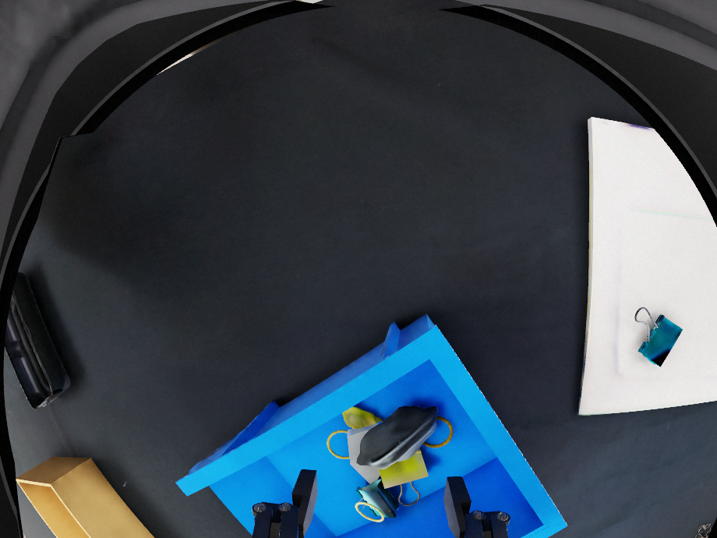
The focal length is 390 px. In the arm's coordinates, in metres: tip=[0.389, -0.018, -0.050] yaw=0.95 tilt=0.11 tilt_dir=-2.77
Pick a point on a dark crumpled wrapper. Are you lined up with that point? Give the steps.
Dark crumpled wrapper: at (416, 426)
Going straight down, the gripper lands at: (387, 451)
Gap right in the picture ≈ 0.014 m
Gap up in the picture ≈ 0.015 m
Picture right, in the arm's axes = (cos(yaw), sin(yaw)) = (cos(0.95), sin(0.95)) = (0.582, 0.813)
Picture up, in the arm's axes = (-sin(yaw), cos(yaw)) = (-0.813, 0.582)
Move = gap right × picture right + gap up × picture up = 0.014 × (0.582, 0.813) + 0.015 × (-0.813, 0.582) = (-0.004, 0.020) m
New position = tip + move = (0.389, -0.018) + (-0.004, 0.020) = (0.385, 0.002) m
Length of the move = √((-0.004)² + 0.020²) = 0.02040 m
Lined up (within 0.02 m)? 0.02040 ≥ 0.02, so no
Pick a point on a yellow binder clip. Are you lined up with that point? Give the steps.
Yellow binder clip: at (400, 472)
Going straight down, the gripper lands at: (387, 451)
Gap right in the picture ≈ 0.009 m
Gap up in the picture ≈ -0.016 m
Picture right, in the arm's axes = (cos(yaw), sin(yaw)) = (cos(0.95), sin(0.95)) = (0.582, 0.813)
Picture up, in the arm's axes = (-sin(yaw), cos(yaw)) = (-0.813, 0.582)
Move = gap right × picture right + gap up × picture up = 0.009 × (0.582, 0.813) + (-0.016) × (-0.813, 0.582) = (0.018, -0.002) m
New position = tip + move = (0.389, -0.018) + (0.018, -0.002) = (0.407, -0.020) m
Length of the move = √(0.018² + (-0.002)²) = 0.018 m
Lined up (within 0.02 m)? 0.018 < 0.02, so yes
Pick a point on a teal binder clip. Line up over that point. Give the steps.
Teal binder clip: at (383, 503)
Going straight down, the gripper lands at: (387, 451)
Gap right in the picture ≈ 0.001 m
Gap up in the picture ≈ -0.040 m
Picture right, in the arm's axes = (cos(yaw), sin(yaw)) = (cos(0.95), sin(0.95)) = (0.582, 0.813)
Picture up, in the arm's axes = (-sin(yaw), cos(yaw)) = (-0.813, 0.582)
Move = gap right × picture right + gap up × picture up = 0.001 × (0.582, 0.813) + (-0.040) × (-0.813, 0.582) = (0.033, -0.022) m
New position = tip + move = (0.389, -0.018) + (0.033, -0.022) = (0.422, -0.040) m
Length of the move = √(0.033² + (-0.022)²) = 0.040 m
Lined up to begin with (within 0.02 m)? 0.040 ≥ 0.02, so no
